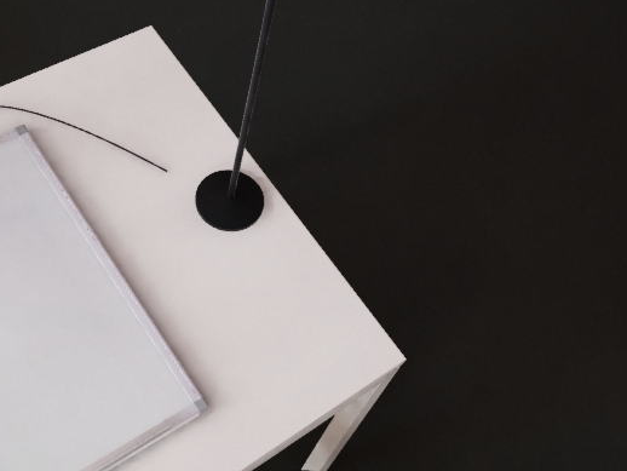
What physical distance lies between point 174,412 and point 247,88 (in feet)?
4.63

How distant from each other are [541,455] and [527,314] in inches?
14.77

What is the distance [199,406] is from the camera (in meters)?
1.49

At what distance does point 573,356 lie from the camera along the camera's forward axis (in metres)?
2.50

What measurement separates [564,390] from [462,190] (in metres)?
0.61

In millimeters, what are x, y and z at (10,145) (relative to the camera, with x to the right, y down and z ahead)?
(-513, -152, 1650)

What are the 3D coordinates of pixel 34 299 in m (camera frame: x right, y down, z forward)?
(-0.436, 0.100, 1.528)

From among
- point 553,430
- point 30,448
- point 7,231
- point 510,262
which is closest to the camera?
point 30,448

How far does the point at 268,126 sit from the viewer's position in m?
2.67

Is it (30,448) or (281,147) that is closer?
(30,448)

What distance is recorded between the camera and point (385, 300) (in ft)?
8.14

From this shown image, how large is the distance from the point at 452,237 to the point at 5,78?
4.167ft

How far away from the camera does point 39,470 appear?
55.46 inches

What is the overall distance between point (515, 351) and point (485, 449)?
0.28 meters

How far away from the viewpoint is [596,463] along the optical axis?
2372mm

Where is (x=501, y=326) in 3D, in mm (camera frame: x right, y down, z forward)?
(488, 235, 2506)

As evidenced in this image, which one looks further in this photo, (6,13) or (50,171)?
(6,13)

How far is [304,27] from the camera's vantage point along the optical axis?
2865mm

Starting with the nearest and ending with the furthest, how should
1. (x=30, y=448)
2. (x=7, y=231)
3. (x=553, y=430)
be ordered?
(x=30, y=448) < (x=7, y=231) < (x=553, y=430)

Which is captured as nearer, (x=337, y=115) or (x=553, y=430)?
(x=553, y=430)

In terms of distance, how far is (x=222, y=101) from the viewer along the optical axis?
8.811 ft

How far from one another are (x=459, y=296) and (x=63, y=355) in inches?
50.51

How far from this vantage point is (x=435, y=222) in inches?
103.19
